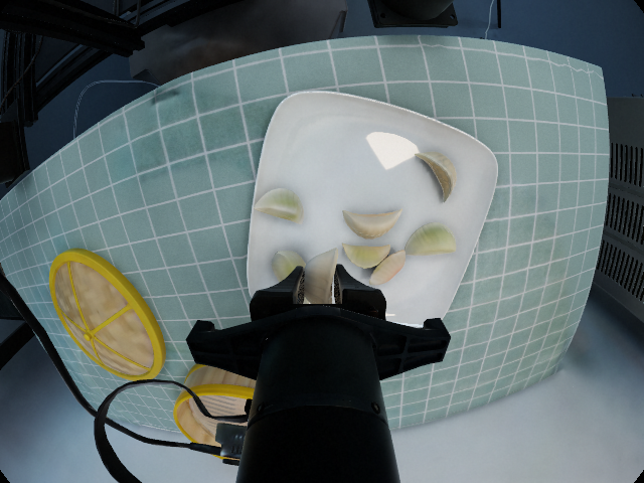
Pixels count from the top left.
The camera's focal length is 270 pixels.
What distance is the beige dumpling at (x=383, y=220) from the camera at, in mm?
=> 244
gripper pushed 20 mm where it points... still short of the pinkish dumpling at (x=394, y=261)? Reply YES or NO.
=> YES
From the wrist camera view, how far is the bamboo steamer lid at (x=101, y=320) from the fingertips, in mm?
=> 345
How much should the hand move up or down, in its own frame, to line up with the green dumpling at (x=427, y=236), in mm? Use signs: + is down.
=> -17
How big is the sideways gap from the hand to the beige dumpling at (x=383, y=220), and which way, in mm? Use signs: + is left.
=> -59
How far is the green dumpling at (x=427, y=236) from me, looking through this camera, in mm?
=> 255
Left of the end effector or right of it, where's the green dumpling at (x=427, y=236)?
=> right
